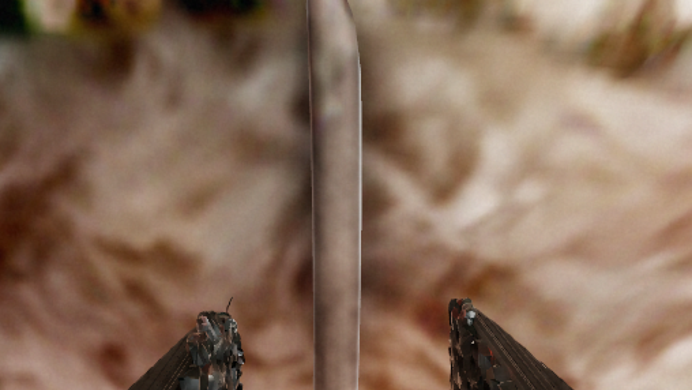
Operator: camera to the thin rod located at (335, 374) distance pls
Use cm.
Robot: Roughly 11.2 centimetres.
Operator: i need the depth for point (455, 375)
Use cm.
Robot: Around 9.6 centimetres.
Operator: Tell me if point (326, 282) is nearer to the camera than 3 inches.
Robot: no
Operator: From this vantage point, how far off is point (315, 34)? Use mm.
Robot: 92 millimetres.
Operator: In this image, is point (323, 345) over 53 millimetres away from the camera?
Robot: yes
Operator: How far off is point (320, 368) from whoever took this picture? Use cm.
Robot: It's 11.3 centimetres away.
